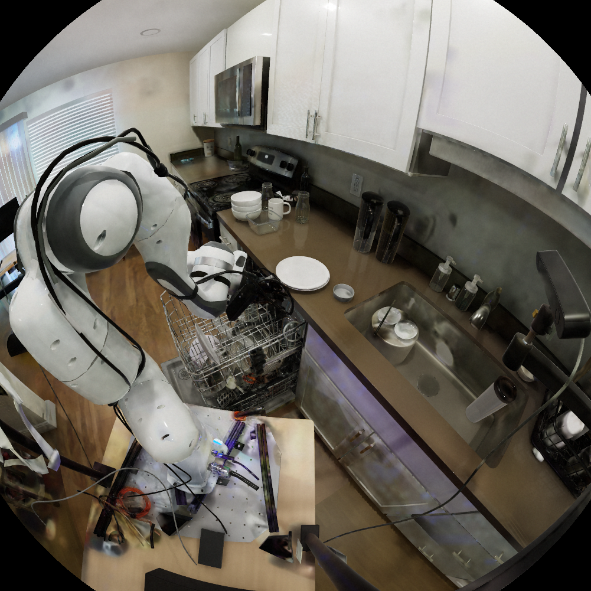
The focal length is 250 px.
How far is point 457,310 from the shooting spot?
2.796ft

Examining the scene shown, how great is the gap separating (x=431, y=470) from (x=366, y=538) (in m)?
0.876

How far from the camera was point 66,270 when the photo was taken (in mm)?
172

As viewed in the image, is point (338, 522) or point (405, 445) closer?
point (405, 445)

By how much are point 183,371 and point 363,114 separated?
62.11 inches

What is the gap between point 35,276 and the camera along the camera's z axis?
5.64 inches

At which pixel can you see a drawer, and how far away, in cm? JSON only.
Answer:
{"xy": [408, 531], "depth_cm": 69.4}

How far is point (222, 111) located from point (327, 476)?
97.08 inches

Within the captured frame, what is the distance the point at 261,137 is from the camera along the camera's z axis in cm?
180.4

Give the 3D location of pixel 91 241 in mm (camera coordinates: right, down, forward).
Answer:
(-166, -44, 149)

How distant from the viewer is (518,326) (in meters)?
0.674

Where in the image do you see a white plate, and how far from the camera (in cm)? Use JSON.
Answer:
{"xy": [313, 270], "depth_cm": 94.4}

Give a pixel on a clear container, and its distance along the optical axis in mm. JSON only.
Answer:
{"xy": [267, 219], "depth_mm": 1239}

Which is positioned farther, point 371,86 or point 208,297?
point 371,86

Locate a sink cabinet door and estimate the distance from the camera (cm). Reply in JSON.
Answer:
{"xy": [377, 461], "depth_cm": 75.9}

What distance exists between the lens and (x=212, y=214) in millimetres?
1351

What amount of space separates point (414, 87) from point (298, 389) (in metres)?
1.336

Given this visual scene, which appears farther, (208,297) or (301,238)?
(301,238)

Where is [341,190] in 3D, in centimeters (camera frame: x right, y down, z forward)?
(26.4, -60.3, 131.2)

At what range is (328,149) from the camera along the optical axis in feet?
4.115

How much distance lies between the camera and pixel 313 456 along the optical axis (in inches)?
24.51
